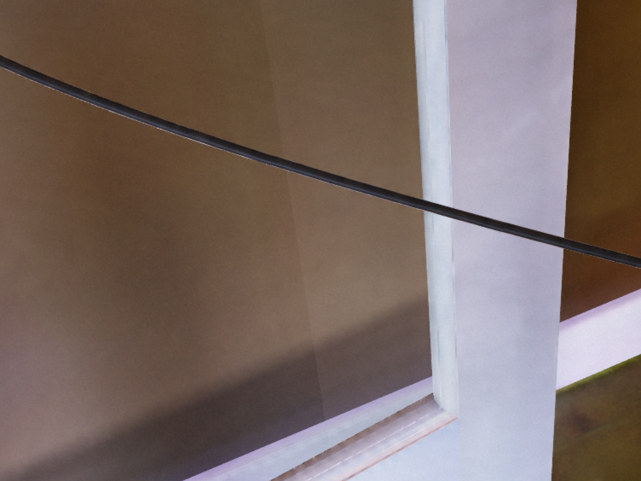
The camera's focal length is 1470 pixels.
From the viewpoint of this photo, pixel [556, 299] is 3.8 ft away.
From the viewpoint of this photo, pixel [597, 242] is 4.6 ft away.
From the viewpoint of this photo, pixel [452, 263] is 3.5 ft away.
